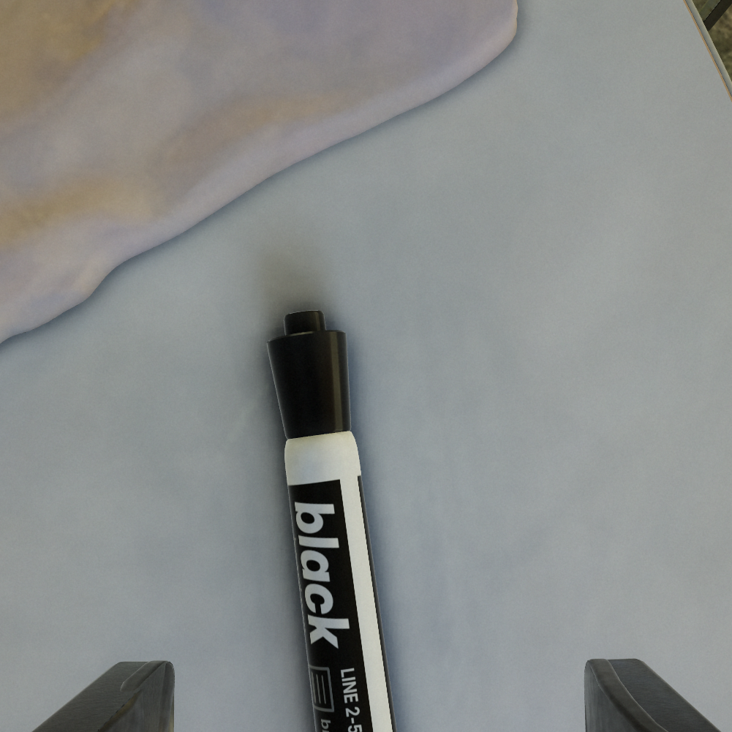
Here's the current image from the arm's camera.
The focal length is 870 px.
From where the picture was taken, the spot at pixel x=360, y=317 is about 21.6 cm away.
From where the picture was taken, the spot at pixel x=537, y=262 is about 21.8 cm away.
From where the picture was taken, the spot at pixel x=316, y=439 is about 19.6 cm away.
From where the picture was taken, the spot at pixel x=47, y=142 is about 20.2 cm away.
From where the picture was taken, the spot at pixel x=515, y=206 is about 21.9 cm away.
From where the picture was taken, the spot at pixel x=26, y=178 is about 20.3 cm away.
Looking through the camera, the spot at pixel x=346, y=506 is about 19.5 cm away.
